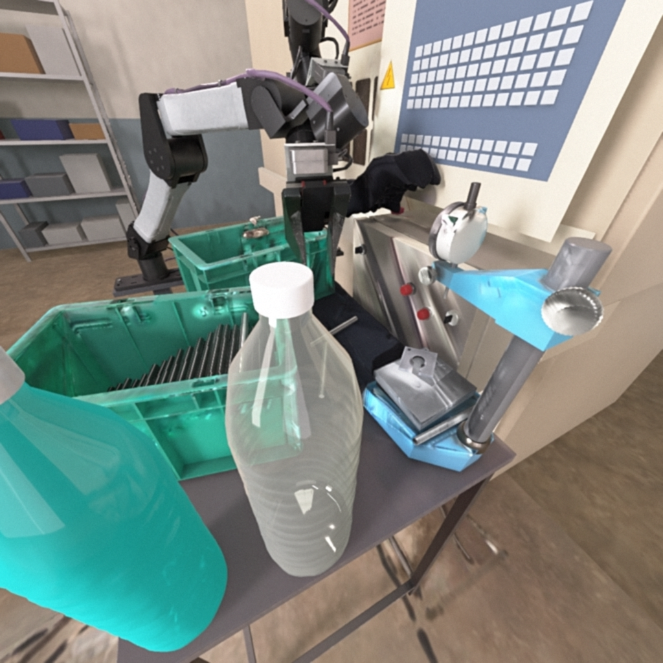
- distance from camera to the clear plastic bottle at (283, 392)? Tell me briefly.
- Close to 0.145 m.
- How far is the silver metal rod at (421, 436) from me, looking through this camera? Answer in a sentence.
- It's about 0.351 m away.
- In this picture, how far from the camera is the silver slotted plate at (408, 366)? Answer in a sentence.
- It's about 0.431 m away.
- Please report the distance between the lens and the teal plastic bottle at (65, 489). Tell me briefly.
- 0.122 m or so.
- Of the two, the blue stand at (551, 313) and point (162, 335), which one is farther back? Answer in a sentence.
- Point (162, 335) is further.
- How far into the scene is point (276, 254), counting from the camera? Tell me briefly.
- Somewhere near 0.594 m.
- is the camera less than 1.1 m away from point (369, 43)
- Yes
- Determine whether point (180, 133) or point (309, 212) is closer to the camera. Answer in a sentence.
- Point (309, 212) is in front.
